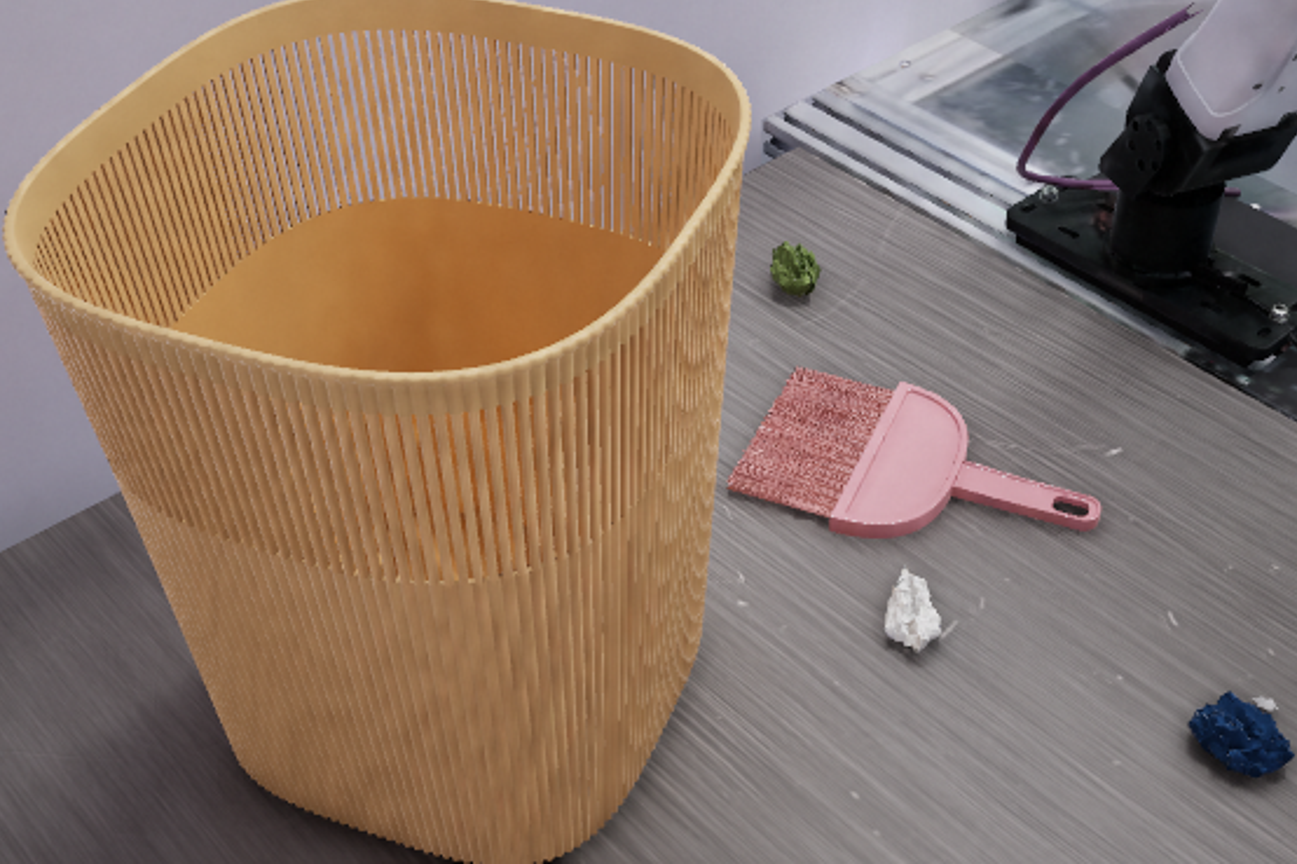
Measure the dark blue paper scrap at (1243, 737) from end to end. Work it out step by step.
Physical size ≈ 4.1 cm
Edges: (1210, 704), (1275, 769)
Size in pixels = √((1275 - 1210)² + (769 - 704)²) = 92 px
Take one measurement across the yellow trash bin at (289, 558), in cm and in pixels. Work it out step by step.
Physical size ≈ 24.8 cm
Edges: (75, 390), (718, 452)
Size in pixels = √((718 - 75)² + (452 - 390)²) = 646 px
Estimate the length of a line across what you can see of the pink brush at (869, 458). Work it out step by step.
Physical size ≈ 17.2 cm
Edges: (751, 440), (1060, 487)
Size in pixels = √((1060 - 751)² + (487 - 440)²) = 313 px
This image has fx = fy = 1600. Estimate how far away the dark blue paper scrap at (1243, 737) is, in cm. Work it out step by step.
Depth = focal length × physical size / size in pixels = 1600 × 4.1 / 92 = 71.3 cm
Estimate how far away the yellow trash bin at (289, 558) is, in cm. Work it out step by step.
Depth = focal length × physical size / size in pixels = 1600 × 24.8 / 646 = 61.4 cm
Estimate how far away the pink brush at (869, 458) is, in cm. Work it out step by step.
Depth = focal length × physical size / size in pixels = 1600 × 17.2 / 313 = 87.9 cm
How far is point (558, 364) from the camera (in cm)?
51.4
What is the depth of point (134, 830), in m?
0.72
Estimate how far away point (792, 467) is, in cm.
88.8
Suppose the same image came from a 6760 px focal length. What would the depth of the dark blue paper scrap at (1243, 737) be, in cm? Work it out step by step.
Depth = focal length × physical size / size in pixels = 6760 × 4.1 / 92 = 301.3 cm
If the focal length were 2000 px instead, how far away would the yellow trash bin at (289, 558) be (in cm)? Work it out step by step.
Depth = focal length × physical size / size in pixels = 2000 × 24.8 / 646 = 76.8 cm
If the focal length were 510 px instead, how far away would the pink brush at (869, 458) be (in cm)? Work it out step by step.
Depth = focal length × physical size / size in pixels = 510 × 17.2 / 313 = 28.0 cm
